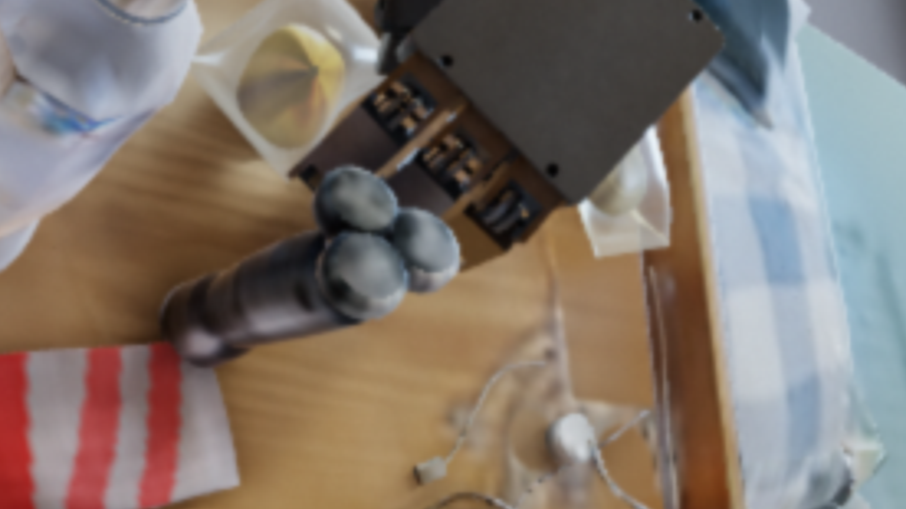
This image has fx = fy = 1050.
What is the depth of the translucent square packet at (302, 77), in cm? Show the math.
True size ≈ 6.4 cm
Edges: (246, 14), (337, 116)
Size in the image = √((337 - 246)² + (116 - 14)²) = 137 px
Depth = focal length × true size / size in the image = 1050 × 6.4 / 137 = 49.1 cm
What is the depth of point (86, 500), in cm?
36.2
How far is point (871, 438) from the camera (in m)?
0.955
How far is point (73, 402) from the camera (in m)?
0.378
